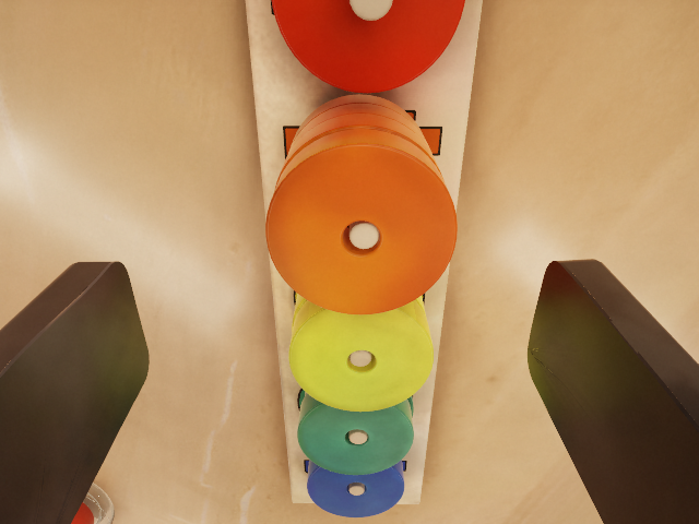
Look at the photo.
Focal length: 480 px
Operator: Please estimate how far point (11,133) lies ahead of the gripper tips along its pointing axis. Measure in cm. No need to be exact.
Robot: 7 cm or so.
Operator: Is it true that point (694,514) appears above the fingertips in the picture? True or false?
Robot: False.
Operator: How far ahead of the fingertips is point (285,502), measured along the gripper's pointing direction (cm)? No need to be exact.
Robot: 7 cm forward.
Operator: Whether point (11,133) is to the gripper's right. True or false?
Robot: false
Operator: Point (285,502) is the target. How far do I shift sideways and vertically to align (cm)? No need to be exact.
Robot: That's 3 cm to the left and 16 cm down.
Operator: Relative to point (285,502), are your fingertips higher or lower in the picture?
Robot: In the picture, the fingertips appear higher than point (285,502).
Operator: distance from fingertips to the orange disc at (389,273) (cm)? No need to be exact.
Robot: Distance is 2 cm.
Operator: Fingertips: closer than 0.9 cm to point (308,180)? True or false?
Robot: false
